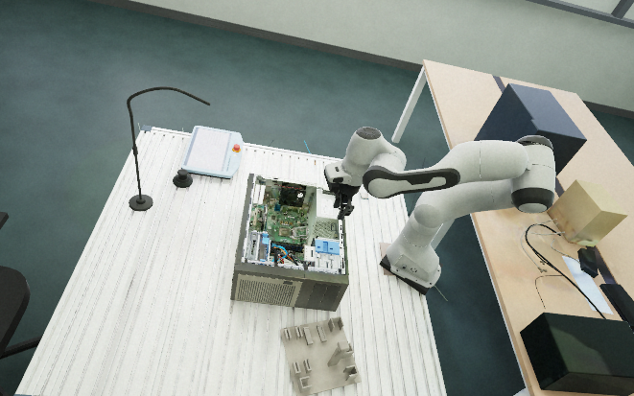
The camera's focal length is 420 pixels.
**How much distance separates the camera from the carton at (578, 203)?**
2.0 m.

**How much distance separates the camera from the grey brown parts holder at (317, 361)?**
1.3 m.

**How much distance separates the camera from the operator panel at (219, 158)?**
1.8 m.

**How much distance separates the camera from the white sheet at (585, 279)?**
1.9 m.

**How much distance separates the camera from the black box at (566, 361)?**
1.4 m.

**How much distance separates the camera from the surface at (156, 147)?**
1.8 m.

